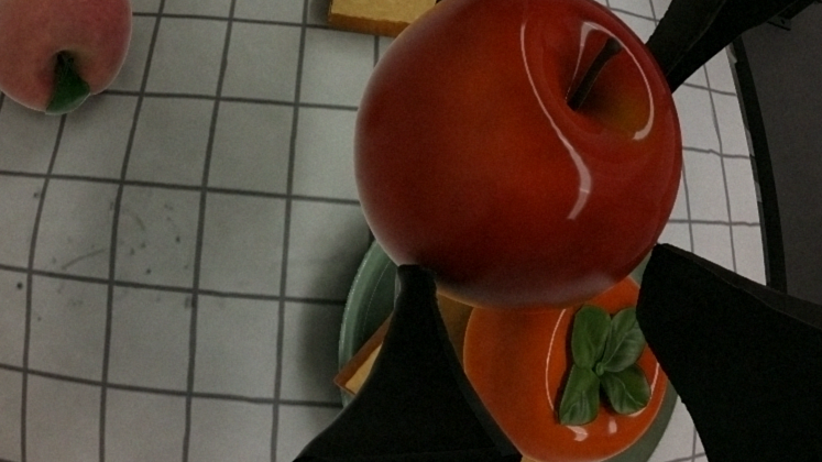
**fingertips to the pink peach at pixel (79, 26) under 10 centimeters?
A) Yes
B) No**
B

